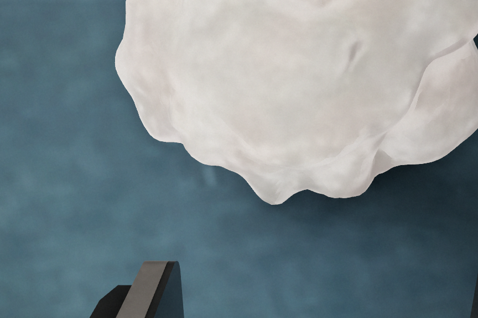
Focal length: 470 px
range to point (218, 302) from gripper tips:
11 cm
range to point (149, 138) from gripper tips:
12 cm
